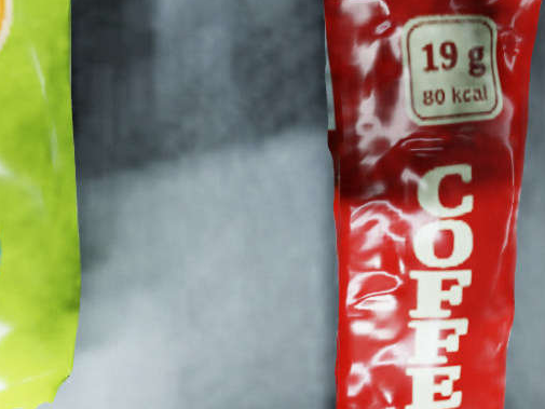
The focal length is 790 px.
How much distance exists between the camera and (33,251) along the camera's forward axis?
10.2 cm

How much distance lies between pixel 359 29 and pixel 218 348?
59mm

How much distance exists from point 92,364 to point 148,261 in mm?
20

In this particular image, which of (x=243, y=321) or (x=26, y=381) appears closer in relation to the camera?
(x=26, y=381)

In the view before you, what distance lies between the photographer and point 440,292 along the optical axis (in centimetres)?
11.8

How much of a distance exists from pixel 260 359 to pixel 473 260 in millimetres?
41

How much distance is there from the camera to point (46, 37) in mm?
93

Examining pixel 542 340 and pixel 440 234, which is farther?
pixel 542 340

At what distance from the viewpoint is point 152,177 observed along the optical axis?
4.86 inches

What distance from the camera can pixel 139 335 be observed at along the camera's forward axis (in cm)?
13.1

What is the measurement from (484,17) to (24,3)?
61mm

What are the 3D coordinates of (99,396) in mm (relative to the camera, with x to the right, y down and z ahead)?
(-29, 32, 133)

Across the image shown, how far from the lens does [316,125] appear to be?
0.408 ft

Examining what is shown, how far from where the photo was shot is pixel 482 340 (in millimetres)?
122

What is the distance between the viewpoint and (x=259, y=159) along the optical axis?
12.5 cm

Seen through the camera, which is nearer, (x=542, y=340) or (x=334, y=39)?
(x=334, y=39)

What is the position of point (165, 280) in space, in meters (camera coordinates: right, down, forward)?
(-0.017, 0.012, 0.129)
